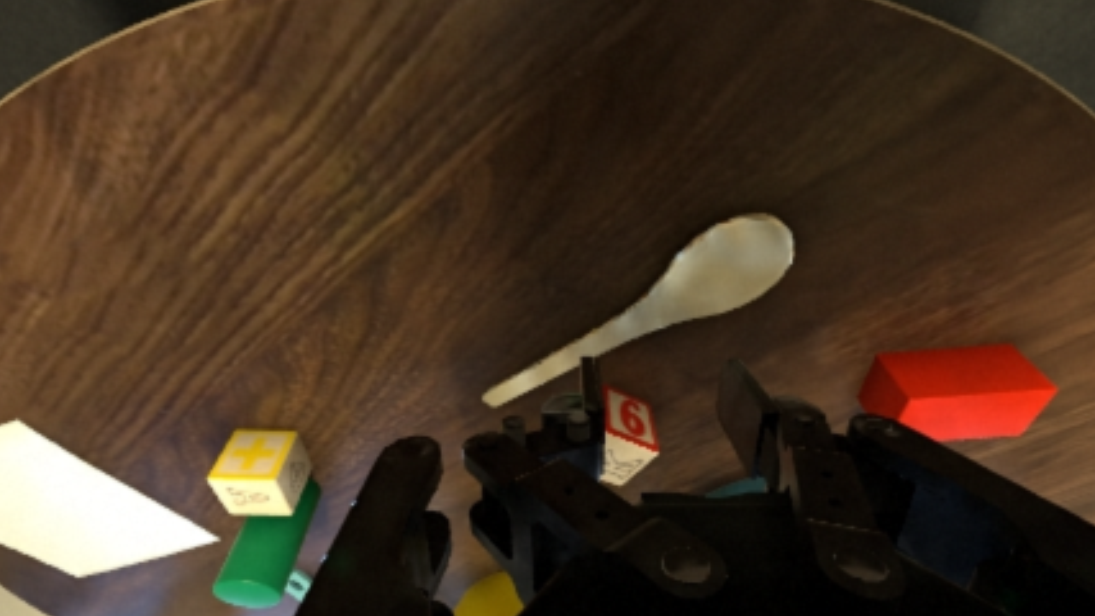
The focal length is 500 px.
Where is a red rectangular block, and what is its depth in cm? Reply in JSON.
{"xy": [983, 404], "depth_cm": 20.7}
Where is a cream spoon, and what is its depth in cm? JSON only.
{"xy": [732, 265], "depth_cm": 18.9}
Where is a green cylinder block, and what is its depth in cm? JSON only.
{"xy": [278, 553], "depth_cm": 24.1}
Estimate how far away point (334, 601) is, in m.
0.077
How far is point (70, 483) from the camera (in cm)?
26.6
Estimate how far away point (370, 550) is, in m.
0.086
